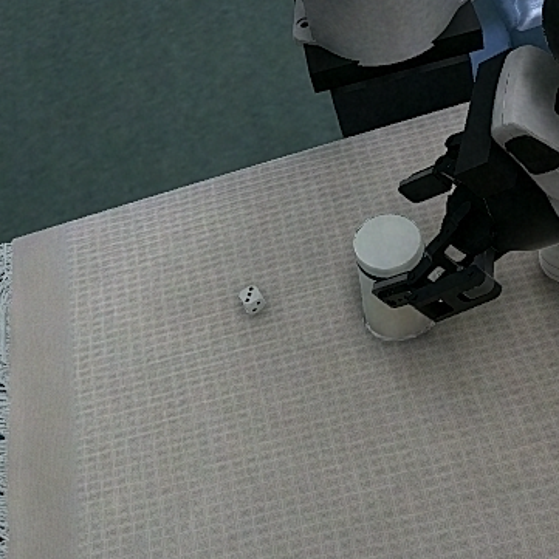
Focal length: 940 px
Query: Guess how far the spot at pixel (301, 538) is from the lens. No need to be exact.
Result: 67 cm.
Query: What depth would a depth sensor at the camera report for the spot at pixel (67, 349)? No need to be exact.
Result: Somewhere near 82 cm.
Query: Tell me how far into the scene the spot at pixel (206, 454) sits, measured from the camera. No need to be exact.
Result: It's about 73 cm away.
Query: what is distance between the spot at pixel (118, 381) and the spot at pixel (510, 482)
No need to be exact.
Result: I'd say 33 cm.
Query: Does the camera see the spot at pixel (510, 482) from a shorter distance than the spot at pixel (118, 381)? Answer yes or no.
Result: yes
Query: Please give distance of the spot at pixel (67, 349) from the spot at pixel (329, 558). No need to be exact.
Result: 30 cm
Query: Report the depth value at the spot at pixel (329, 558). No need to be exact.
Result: I'd say 66 cm.
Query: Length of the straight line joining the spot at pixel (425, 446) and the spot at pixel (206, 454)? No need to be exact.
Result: Best guess: 17 cm.
